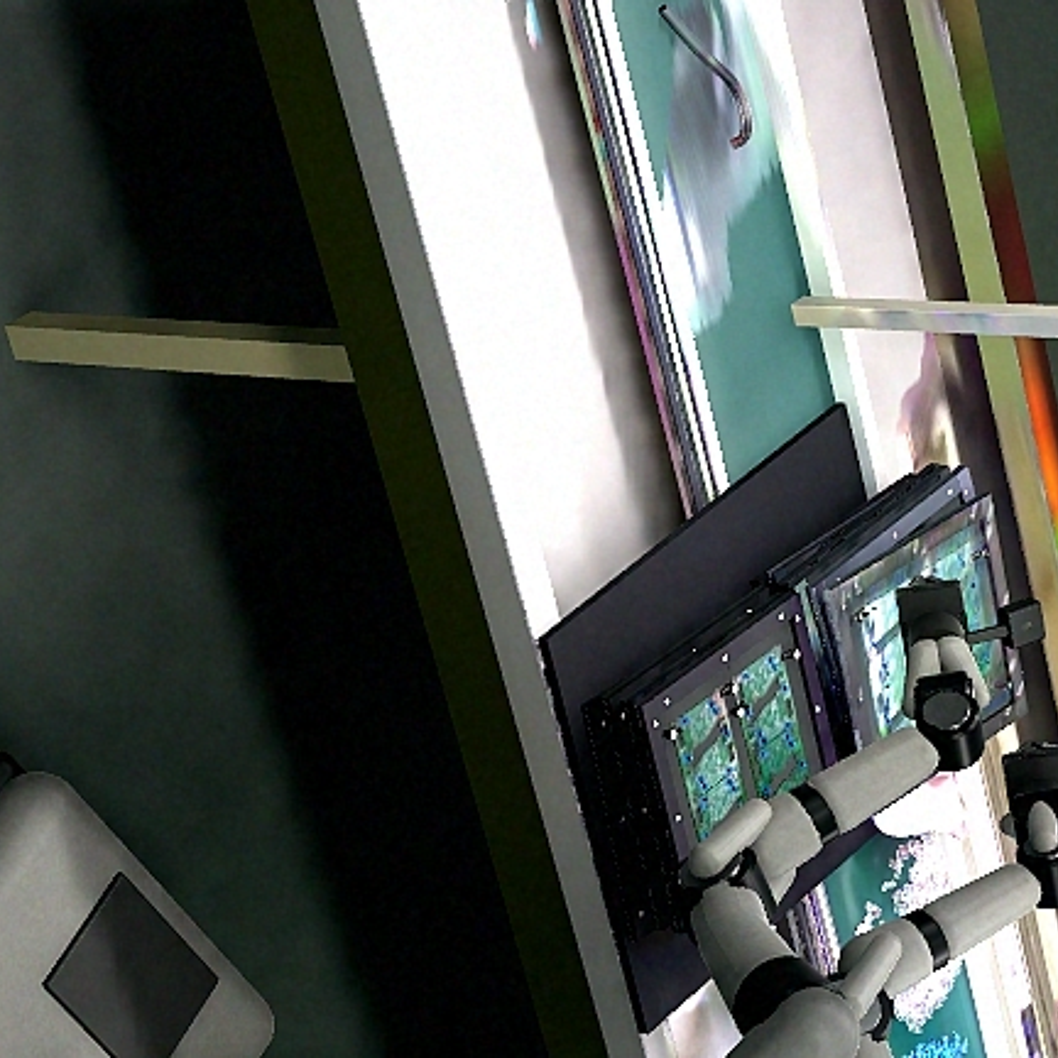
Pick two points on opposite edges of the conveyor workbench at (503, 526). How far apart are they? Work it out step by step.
Actual size ≈ 7.0 cm
Endpoints: (462, 538), (531, 519)
Apparent size = √((531 − 462)² + (538 − 519)²) = 72 px
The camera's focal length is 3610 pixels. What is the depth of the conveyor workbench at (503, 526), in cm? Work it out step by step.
Distance = focal length × actual size ÷ apparent size = 3610 × 7.0 ÷ 72 = 351.0 cm
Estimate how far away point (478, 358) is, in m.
3.416
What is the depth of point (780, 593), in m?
3.717
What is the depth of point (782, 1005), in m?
3.131
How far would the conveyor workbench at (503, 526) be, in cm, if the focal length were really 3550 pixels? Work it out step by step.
Distance = focal length × actual size ÷ apparent size = 3550 × 7.0 ÷ 72 = 345.1 cm
